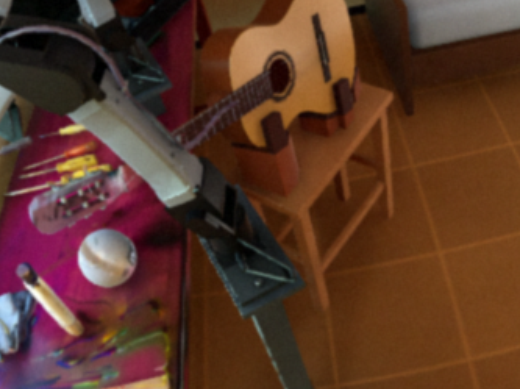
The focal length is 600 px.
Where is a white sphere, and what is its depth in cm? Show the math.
Position in the image: (99, 264)
Edges: (106, 229), (106, 287)
Apparent size = 287 − 229 = 58 px
Real size ≈ 10.2 cm
Distance from the camera = focal length × real size / apparent size = 600 × 10.2 / 58 = 105.5 cm
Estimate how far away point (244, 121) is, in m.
1.32
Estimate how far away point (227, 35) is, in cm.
131.9
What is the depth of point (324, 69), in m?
1.51
